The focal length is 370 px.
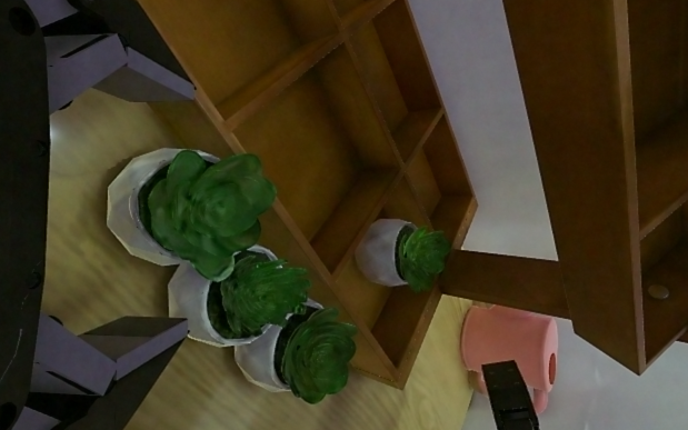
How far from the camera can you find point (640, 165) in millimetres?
216

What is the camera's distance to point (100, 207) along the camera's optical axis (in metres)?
0.205

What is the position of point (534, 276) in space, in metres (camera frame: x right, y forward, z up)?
(0.184, 0.354, -0.056)

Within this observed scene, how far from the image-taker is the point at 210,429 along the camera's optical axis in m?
0.263

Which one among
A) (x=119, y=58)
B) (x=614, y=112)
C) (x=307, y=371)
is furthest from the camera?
(x=307, y=371)

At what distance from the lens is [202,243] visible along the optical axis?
7.38 inches

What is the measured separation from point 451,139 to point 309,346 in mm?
295

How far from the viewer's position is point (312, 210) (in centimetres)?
31.7

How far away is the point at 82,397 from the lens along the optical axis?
111 millimetres

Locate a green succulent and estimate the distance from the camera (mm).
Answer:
[397, 262], 339 mm

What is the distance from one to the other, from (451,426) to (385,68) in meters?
0.503

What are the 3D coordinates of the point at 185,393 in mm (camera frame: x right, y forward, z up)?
(-99, 248, -110)

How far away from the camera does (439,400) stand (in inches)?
20.58

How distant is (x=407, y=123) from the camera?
408 mm

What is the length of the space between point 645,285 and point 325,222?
26.7cm

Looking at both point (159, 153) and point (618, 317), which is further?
point (618, 317)

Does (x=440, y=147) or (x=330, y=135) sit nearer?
(x=330, y=135)

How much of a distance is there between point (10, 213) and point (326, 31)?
10.18 inches
